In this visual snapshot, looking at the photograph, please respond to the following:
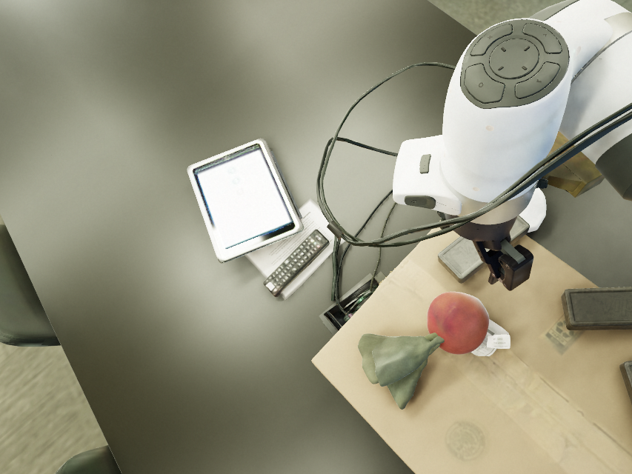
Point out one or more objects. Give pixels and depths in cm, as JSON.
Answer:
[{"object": "dark block", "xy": [592, 312], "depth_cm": 70.3}, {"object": "tablet", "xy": [225, 182], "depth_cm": 122.5}, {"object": "plush turnip", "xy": [397, 367], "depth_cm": 72.5}, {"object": "remote", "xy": [292, 268], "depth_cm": 114.3}]

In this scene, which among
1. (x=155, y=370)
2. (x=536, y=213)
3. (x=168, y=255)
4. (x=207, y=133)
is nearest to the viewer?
(x=536, y=213)

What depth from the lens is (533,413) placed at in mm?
709

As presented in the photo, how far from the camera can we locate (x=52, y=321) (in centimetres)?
129.7

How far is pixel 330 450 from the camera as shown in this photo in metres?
1.015

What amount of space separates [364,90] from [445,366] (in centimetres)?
74.3

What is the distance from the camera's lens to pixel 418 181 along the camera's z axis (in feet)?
1.664

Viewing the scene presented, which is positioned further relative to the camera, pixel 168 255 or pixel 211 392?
pixel 168 255

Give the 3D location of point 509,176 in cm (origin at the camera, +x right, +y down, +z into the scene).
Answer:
(15.3, -4.8, 42.5)

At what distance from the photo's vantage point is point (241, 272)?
3.930 feet

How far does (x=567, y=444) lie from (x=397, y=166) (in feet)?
1.446

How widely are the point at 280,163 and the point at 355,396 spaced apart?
0.653 m

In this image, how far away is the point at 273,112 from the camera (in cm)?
132.5

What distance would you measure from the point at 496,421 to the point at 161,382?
0.735m

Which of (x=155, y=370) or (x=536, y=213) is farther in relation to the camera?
(x=155, y=370)

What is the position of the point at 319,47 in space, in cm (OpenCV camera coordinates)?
(0.9, -48.1, 135.4)

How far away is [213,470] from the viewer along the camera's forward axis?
1063 mm

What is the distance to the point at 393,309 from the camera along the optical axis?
80.3 cm
